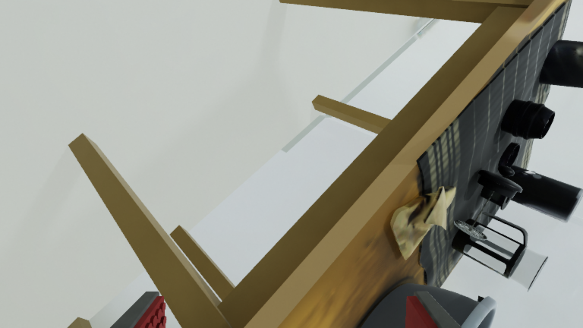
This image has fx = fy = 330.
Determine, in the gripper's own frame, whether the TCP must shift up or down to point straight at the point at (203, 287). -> Down
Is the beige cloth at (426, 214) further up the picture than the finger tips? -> Yes
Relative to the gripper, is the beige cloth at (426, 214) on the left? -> No
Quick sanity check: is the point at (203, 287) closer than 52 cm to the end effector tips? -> Yes
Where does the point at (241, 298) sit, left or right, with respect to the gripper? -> Left
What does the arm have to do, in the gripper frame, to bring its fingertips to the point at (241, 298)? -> Left 6.0 cm, down 14.5 cm, forward 25.7 cm
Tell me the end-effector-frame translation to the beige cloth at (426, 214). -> Right 17.7 cm, down 5.2 cm, forward 29.8 cm
